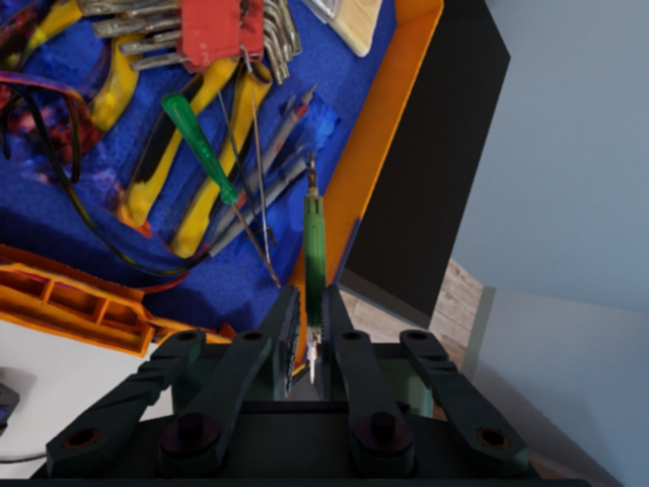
(1) Does the surface at column 106, row 21 fall at a range of less than 0.13 metres from the camera? Write 1 for yes and 0 for no.
Solution: 0
(2) Is the tweezers @ column 246, row 184 more distant from the camera than 0.1 metres? Write 1 for yes and 0 for no.
Solution: 1
(3) depth of the green handled screwdriver @ column 206, row 155
Solution: 0.216 metres
(4) How much more distant from the viewpoint is the surface at column 428, row 183 than the surface at column 239, row 195?
Solution: 0.300 metres
(5) How far from the camera would you say the surface at column 402, row 194 is?
Solution: 0.507 metres
